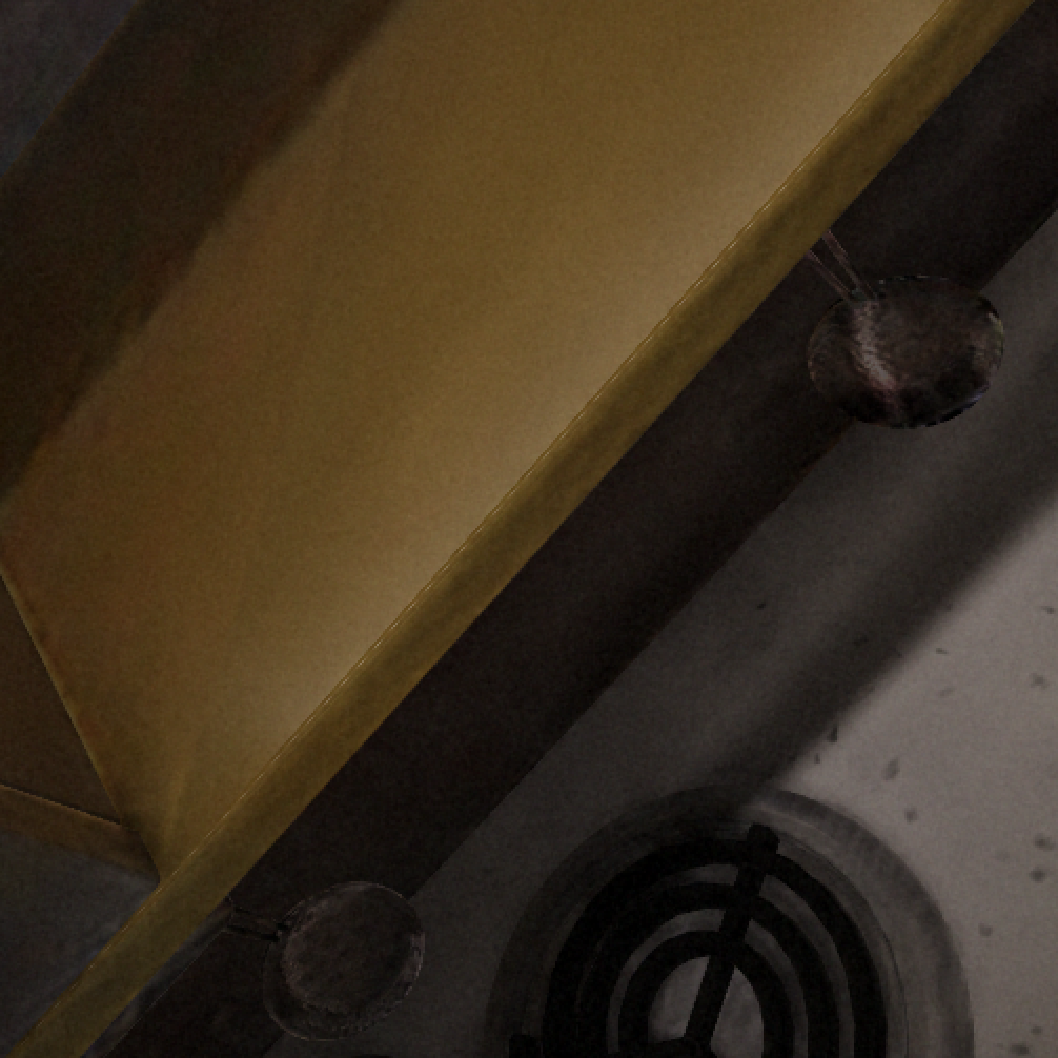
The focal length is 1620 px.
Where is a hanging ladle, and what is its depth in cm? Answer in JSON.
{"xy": [922, 352], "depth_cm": 34.7}
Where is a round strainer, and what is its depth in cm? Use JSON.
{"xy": [375, 953], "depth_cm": 39.3}
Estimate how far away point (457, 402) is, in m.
0.18
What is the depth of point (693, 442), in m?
0.42
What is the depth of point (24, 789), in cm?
18.0
